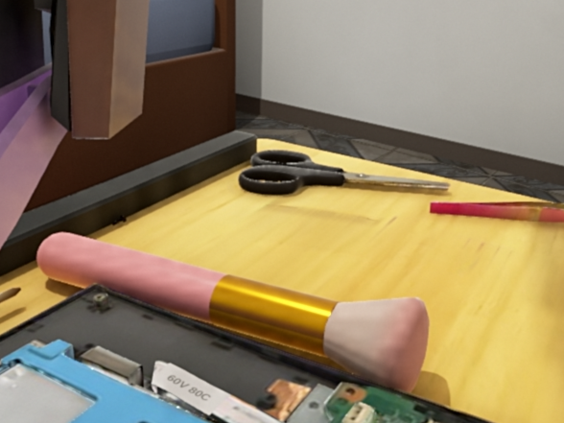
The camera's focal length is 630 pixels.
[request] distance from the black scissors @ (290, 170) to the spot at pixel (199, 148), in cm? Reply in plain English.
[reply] The distance from the black scissors @ (290, 170) to the spot at pixel (199, 148) is 5.0 centimeters.
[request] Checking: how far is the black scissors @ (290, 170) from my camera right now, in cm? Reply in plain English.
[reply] The black scissors @ (290, 170) sit 32.6 centimeters from the camera.
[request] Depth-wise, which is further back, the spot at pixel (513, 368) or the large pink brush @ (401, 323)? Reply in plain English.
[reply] Of the pair the spot at pixel (513, 368) and the large pink brush @ (401, 323), the one farther out is the spot at pixel (513, 368).
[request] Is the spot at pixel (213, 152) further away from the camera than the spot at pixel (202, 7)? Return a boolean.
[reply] false
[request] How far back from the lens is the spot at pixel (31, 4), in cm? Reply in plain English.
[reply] The range from the camera to the spot at pixel (31, 4) is 9.4 centimeters.
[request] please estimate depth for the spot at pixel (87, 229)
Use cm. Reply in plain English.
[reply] The camera's distance to the spot at pixel (87, 229) comes out to 26.5 centimeters.
